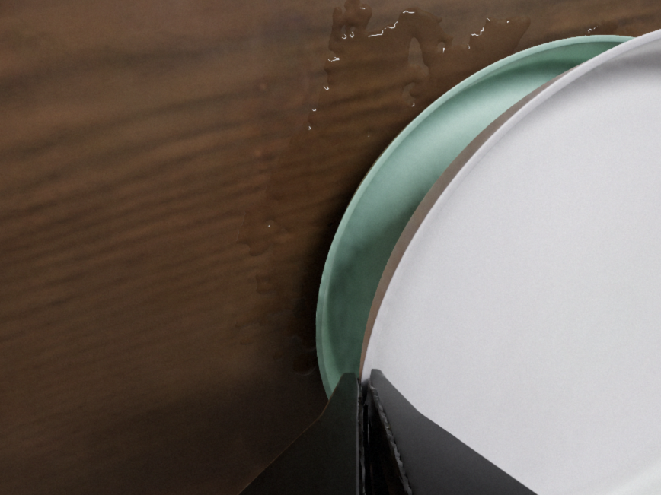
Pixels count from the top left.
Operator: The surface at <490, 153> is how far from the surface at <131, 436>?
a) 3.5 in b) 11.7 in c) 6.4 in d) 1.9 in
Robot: c
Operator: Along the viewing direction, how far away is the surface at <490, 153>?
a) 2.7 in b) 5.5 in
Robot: b
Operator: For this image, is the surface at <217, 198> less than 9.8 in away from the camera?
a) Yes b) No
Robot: a
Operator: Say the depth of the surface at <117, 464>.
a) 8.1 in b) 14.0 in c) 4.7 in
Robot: a
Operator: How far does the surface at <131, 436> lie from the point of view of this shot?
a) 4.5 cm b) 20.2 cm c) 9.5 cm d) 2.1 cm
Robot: b
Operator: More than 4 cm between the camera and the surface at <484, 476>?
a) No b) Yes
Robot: b
